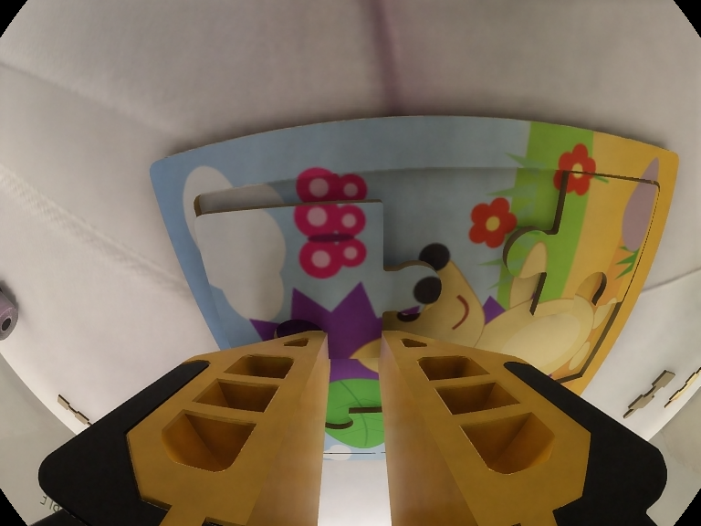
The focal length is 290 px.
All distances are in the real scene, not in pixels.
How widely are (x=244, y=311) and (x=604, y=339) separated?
0.13 metres

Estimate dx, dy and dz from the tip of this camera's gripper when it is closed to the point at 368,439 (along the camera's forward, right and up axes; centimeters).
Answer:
(3.2, 0.7, -5.4)

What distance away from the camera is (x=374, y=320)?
0.07m

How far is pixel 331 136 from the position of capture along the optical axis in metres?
0.05

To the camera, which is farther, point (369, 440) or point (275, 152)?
point (369, 440)

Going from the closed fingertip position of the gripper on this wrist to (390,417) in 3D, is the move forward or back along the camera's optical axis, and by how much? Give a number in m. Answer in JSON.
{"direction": "back", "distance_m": 0.020}

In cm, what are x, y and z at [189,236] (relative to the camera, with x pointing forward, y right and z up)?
(6.2, -3.9, 0.6)

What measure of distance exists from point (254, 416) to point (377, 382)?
0.07 metres

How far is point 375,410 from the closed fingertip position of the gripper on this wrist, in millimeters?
39

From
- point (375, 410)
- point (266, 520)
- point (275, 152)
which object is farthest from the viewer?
point (375, 410)

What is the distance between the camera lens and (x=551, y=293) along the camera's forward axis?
0.07 metres

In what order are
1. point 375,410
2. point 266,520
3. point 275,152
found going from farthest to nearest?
1. point 375,410
2. point 275,152
3. point 266,520

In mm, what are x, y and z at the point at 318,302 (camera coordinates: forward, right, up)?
(67, -8, -9)

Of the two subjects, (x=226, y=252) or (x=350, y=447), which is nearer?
(x=226, y=252)

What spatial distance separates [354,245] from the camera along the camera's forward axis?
6.1 cm

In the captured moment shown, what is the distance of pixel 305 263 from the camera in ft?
0.20

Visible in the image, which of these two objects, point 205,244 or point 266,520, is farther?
point 205,244

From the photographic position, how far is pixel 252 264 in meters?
0.06

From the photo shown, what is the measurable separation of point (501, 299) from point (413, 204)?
0.125ft

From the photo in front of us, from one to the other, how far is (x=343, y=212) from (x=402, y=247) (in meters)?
0.02

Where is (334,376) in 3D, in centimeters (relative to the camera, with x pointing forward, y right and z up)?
(8.9, -0.5, -3.7)

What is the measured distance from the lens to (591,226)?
56 mm

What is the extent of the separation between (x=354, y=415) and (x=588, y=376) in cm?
10.5

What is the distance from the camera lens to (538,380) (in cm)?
3.8

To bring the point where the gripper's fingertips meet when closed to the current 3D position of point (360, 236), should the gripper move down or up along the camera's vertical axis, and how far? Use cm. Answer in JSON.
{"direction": "up", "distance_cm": 2.8}

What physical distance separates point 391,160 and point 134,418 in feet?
0.20

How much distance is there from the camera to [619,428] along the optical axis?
0.02 m
